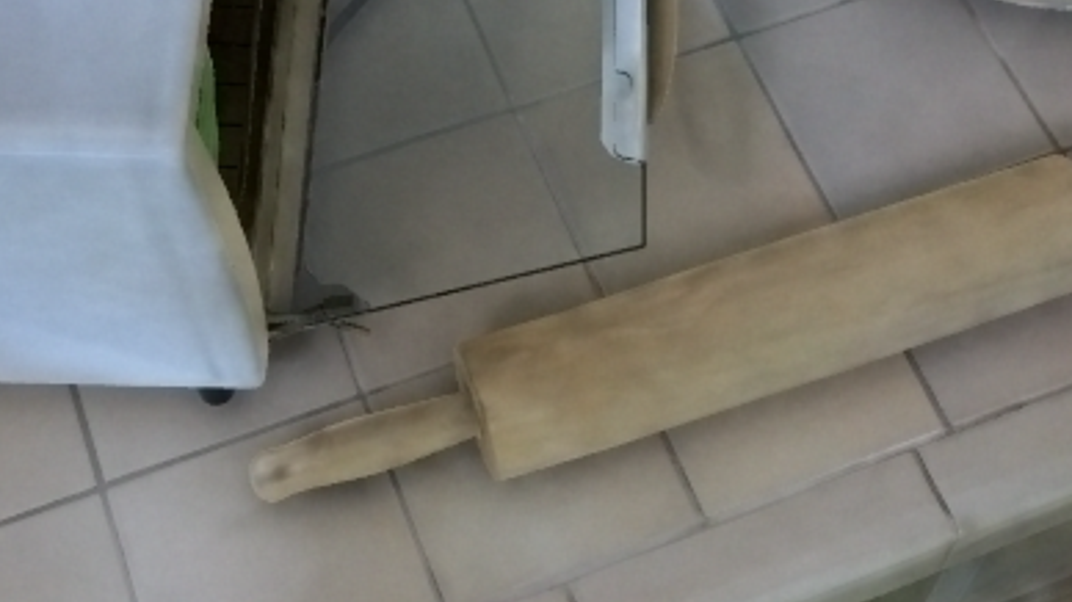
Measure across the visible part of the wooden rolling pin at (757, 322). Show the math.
Real size ≈ 5.9 cm
Opposite edges: (736, 254), (780, 391)
Apparent size = sqrt((780 - 736)^2 + (391 - 254)^2) = 144 px
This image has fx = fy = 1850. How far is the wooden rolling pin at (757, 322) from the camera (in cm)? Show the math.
Depth = focal length * real size / apparent size = 1850 * 5.9 / 144 = 75.8 cm
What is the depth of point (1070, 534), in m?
0.872
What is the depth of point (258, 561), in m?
0.743
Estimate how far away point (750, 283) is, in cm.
74.4
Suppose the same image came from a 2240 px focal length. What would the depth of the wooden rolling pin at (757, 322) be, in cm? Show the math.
Depth = focal length * real size / apparent size = 2240 * 5.9 / 144 = 91.8 cm
